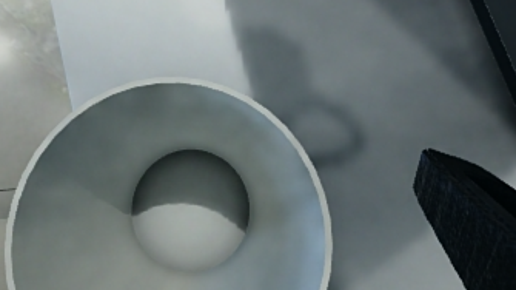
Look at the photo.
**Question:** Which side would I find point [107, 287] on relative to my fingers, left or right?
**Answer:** left

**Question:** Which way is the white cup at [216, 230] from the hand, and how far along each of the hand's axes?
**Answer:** right by 0.6 cm, down by 8.0 cm and forward by 6.5 cm

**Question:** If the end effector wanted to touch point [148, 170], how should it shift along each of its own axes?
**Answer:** left by 2.4 cm, down by 5.9 cm and forward by 8.1 cm

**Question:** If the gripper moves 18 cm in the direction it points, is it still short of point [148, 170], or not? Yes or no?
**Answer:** no

